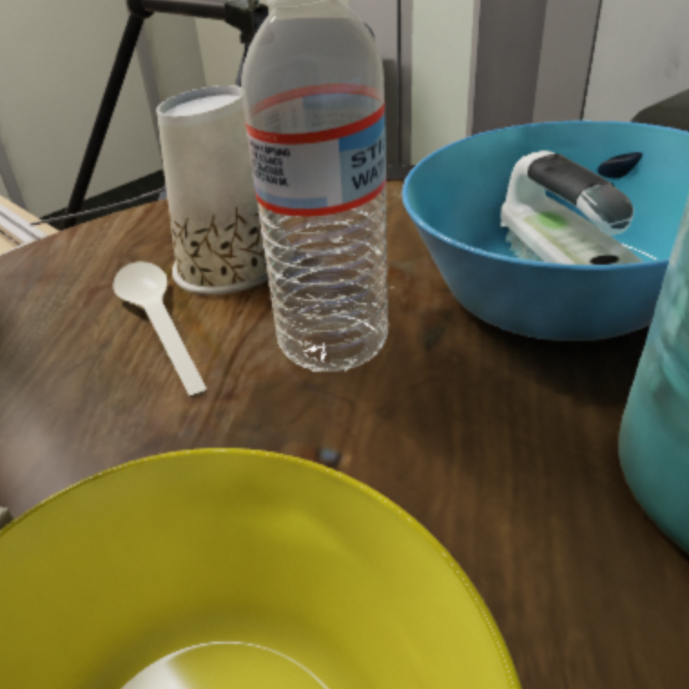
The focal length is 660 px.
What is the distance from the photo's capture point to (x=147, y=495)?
231 mm

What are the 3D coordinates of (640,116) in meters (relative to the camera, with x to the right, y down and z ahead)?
(0.568, -0.457, 1.478)

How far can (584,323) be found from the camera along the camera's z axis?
0.356m

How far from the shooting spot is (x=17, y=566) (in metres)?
0.207

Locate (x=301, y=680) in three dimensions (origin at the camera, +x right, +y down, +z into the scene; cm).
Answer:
(-1.8, 11.9, 23.2)

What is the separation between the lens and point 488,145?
44.8 cm

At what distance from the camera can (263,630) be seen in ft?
0.801

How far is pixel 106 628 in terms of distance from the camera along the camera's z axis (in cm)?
23.0

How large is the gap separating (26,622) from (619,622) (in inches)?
8.22

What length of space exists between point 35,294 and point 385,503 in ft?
1.159

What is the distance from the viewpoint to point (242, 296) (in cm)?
43.6

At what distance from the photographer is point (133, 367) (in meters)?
0.382

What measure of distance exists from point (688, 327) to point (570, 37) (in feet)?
6.062
